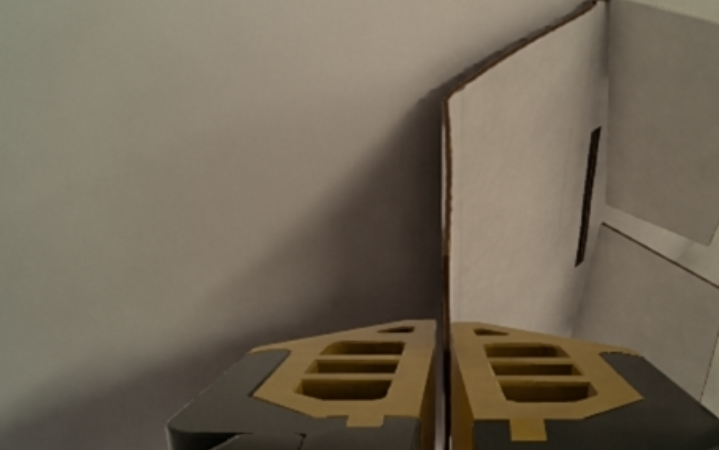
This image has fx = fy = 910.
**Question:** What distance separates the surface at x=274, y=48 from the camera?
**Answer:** Around 0.126 m.

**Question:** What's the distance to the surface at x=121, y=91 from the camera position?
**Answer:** Close to 0.113 m.

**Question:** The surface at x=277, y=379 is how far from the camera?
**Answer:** 0.110 m from the camera.

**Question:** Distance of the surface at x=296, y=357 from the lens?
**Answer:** I'd estimate 0.122 m.

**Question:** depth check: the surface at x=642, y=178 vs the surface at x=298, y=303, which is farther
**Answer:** My answer is the surface at x=642, y=178.

